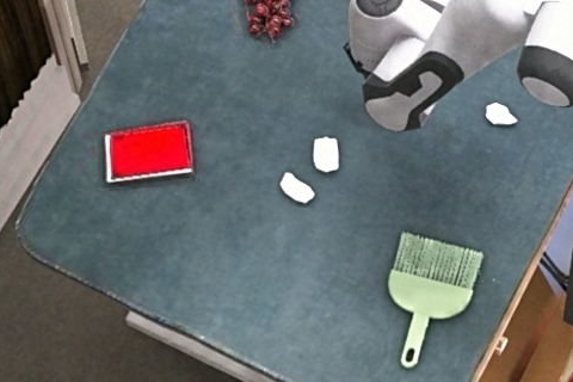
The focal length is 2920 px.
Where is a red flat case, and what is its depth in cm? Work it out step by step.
Position in the image: (147, 146)
Endpoints: (105, 158), (190, 147)
Size in the image = √((190 - 105)² + (158 - 147)²) = 86 px
Real size ≈ 12.8 cm
Distance = focal length · real size / size in the image = 2920 · 12.8 / 86 = 434.6 cm
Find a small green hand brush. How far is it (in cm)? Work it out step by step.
Position in the image: (456, 297)
Endpoints: (406, 367), (444, 242)
Size in the image = √((444 - 406)² + (367 - 242)²) = 131 px
Real size ≈ 19.6 cm
Distance = focal length · real size / size in the image = 2920 · 19.6 / 131 = 436.9 cm
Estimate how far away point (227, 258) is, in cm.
428.8
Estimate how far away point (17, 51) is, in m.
4.776
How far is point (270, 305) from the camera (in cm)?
425.7
